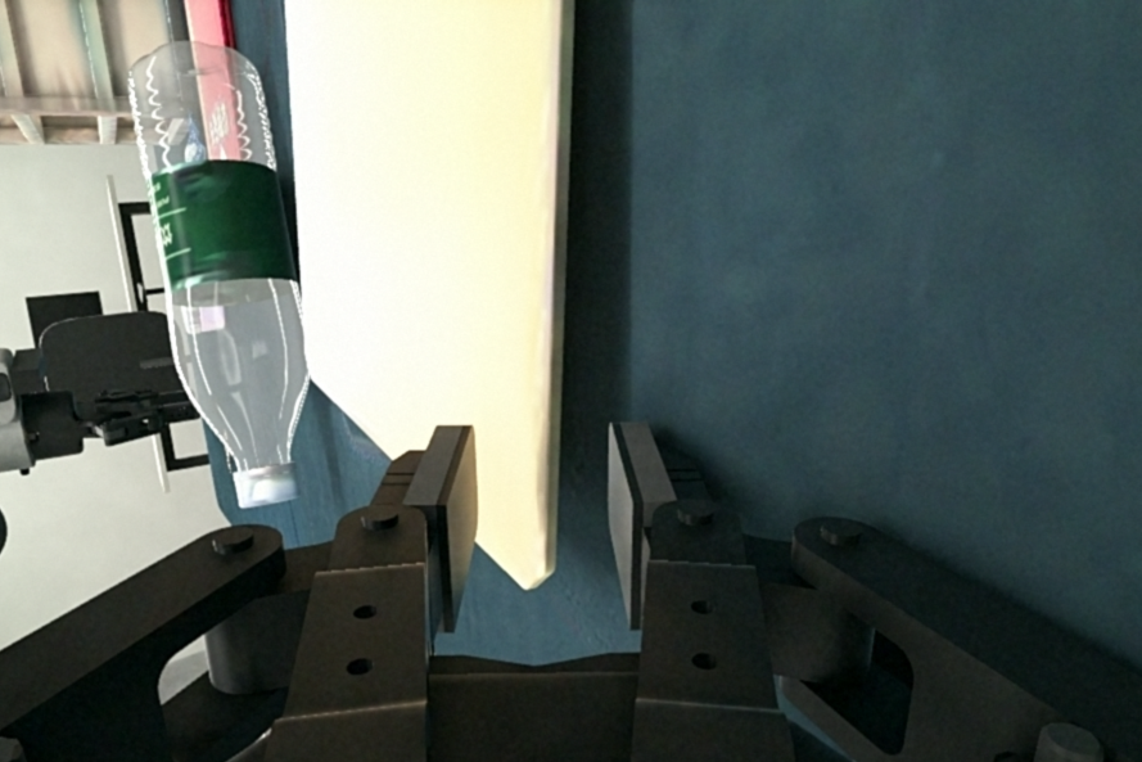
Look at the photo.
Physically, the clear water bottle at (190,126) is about 0.206 metres in length.
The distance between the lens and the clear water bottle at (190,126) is 0.392 metres.
